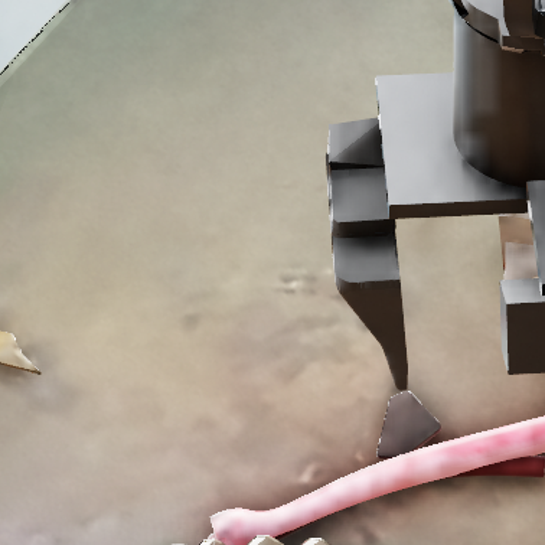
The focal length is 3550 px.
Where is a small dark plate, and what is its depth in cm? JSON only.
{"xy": [413, 418], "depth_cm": 132.3}
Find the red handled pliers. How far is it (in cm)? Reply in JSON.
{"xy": [518, 457], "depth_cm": 131.1}
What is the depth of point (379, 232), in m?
1.126
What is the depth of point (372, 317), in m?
1.130
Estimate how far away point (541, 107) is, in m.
1.079
